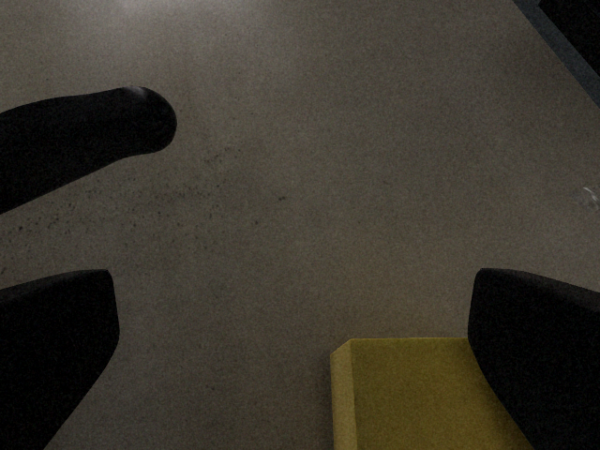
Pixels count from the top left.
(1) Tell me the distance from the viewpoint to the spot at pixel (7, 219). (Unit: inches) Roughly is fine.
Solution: 7
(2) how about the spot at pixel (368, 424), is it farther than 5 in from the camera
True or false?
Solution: false
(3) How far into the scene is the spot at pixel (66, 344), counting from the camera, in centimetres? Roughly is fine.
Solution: 7
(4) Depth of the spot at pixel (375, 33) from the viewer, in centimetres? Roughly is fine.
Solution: 23
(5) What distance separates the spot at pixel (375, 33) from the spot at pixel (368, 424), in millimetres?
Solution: 231
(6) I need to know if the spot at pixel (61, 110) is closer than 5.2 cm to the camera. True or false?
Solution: false
